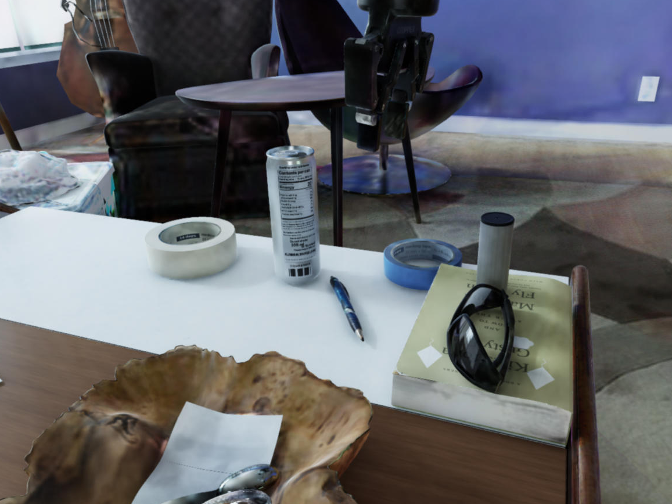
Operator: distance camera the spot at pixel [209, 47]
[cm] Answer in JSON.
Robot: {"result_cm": 214.7}
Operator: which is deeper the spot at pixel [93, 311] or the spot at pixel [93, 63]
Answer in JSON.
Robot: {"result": "spot at pixel [93, 63]"}
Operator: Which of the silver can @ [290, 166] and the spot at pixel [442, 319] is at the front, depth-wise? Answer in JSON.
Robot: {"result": "spot at pixel [442, 319]"}
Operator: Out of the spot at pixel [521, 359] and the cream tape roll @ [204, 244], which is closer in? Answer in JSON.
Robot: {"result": "spot at pixel [521, 359]"}
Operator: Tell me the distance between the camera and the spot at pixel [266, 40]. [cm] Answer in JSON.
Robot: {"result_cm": 217.0}
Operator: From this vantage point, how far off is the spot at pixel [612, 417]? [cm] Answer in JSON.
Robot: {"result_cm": 101.5}
